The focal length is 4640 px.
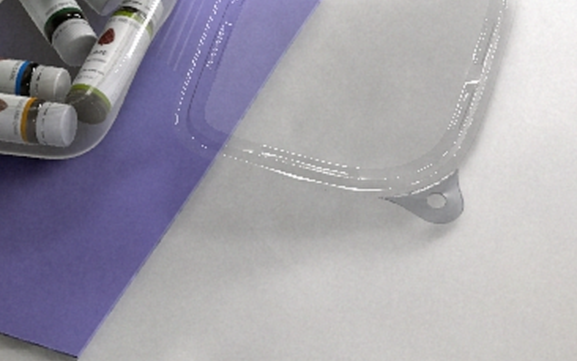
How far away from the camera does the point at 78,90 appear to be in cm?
235.1

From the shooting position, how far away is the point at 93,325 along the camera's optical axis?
2277 millimetres

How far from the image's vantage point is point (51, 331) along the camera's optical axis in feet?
7.48

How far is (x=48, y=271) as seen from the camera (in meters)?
2.31

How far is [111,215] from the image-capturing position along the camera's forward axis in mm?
2325

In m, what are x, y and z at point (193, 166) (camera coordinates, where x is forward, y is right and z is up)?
(2.337, -0.048, 0.007)

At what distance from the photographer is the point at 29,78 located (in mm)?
2365

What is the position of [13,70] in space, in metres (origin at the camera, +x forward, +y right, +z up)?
(2.368, -0.140, 0.056)

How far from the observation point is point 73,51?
2383 millimetres

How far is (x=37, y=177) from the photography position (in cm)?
235.2

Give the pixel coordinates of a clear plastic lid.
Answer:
(346,71)
